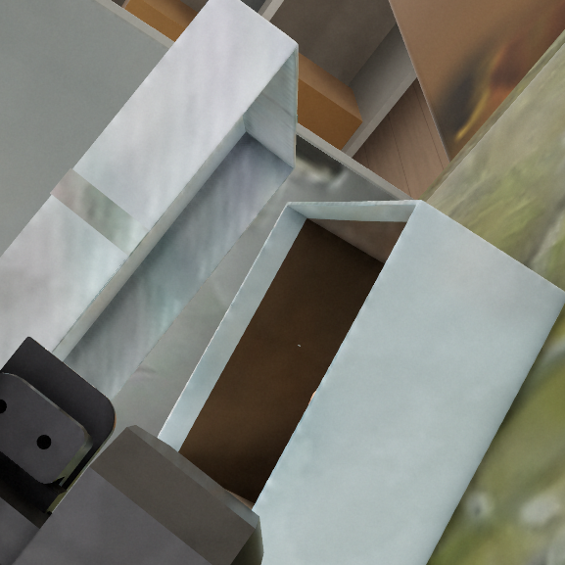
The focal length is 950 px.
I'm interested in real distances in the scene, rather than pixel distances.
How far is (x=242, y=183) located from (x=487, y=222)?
118 millimetres

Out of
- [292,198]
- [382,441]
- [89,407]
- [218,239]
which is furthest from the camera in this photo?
[292,198]

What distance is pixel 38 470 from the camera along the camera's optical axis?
0.648ft

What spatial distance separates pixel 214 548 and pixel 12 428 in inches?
1.97

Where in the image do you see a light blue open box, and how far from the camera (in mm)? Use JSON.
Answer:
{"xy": [467, 316], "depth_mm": 353}

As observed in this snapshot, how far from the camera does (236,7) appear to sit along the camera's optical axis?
0.947ft

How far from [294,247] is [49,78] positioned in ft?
0.525

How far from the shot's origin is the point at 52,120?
0.520 metres

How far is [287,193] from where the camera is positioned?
1.795ft

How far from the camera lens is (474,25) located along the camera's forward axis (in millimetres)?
702

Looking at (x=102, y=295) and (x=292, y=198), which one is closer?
(x=102, y=295)

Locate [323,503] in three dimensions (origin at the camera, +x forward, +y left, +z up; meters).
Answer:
(0.342, -0.015, -0.080)

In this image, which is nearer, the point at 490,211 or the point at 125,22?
the point at 490,211

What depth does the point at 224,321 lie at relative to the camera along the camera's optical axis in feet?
1.557

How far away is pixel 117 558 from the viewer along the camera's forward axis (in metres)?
0.183

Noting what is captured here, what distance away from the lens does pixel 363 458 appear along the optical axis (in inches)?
13.61

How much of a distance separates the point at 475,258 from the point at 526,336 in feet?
0.123

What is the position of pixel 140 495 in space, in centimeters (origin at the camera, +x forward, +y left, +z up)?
(18.5, 2.8, -4.2)
